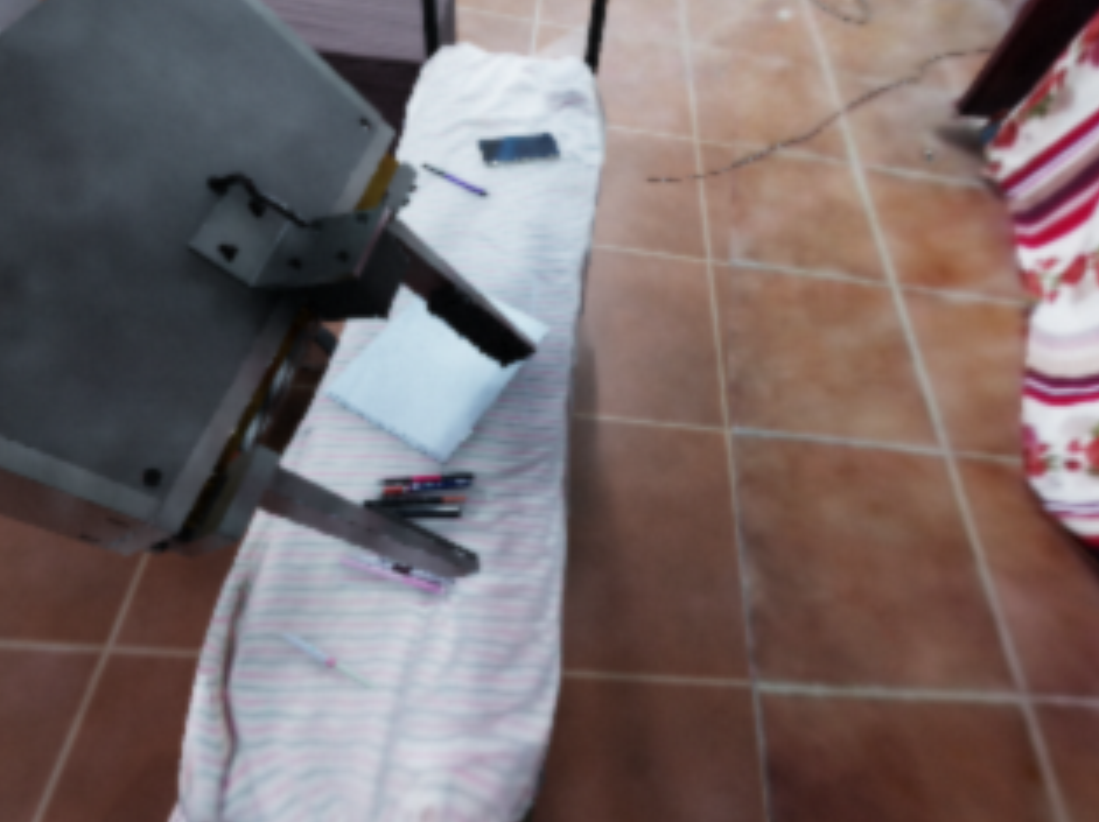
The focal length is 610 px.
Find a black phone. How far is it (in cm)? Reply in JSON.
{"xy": [495, 148], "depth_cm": 121.3}
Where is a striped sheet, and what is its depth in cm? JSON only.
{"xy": [442, 788], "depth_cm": 64.1}
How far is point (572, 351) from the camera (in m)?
1.002
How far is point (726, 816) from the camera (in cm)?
110.6
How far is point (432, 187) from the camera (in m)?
1.144
